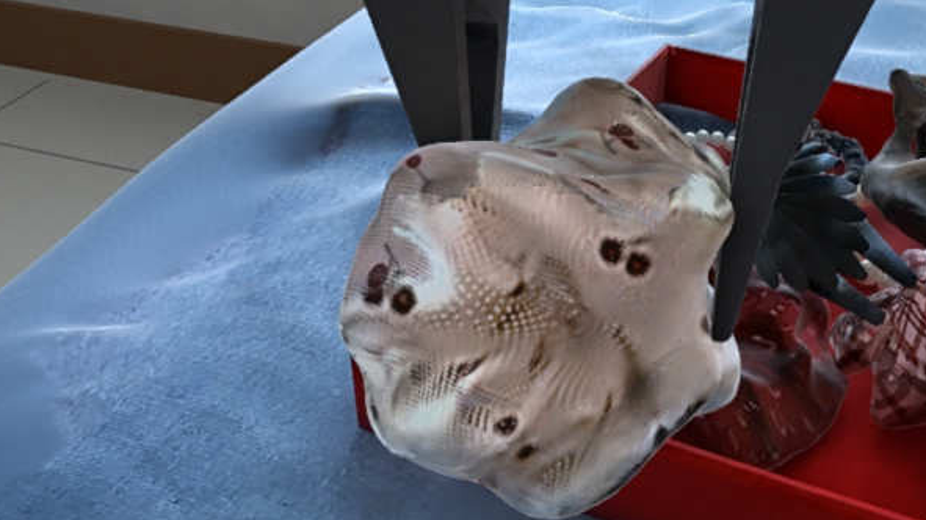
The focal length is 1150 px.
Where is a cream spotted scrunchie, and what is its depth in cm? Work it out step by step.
Location: (517, 340)
Opposite edges: (365, 388), (728, 233)
Size in pixels = sqrt((728 - 365)**2 + (388 - 233)**2) = 395 px
True size ~ 6.6 cm
Depth = focal length * true size / size in pixels = 1150 * 6.6 / 395 = 19.2 cm
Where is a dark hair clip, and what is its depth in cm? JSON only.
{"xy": [824, 229], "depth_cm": 32.9}
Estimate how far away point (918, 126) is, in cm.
42.2
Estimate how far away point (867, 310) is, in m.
0.32
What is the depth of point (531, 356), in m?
0.19
